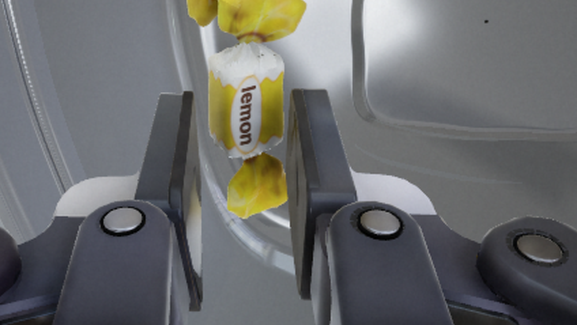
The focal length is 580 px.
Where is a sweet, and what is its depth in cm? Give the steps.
Location: (253, 128)
Edges: (208, 91), (282, 99)
Size in pixels = √((282 - 208)² + (99 - 91)²) = 74 px
Physical size ≈ 1.6 cm
Distance = focal length · physical size / size in pixels = 580 · 1.6 / 74 = 12.5 cm
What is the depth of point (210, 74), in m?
0.122
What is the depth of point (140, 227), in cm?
7.4
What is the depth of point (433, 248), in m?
0.077
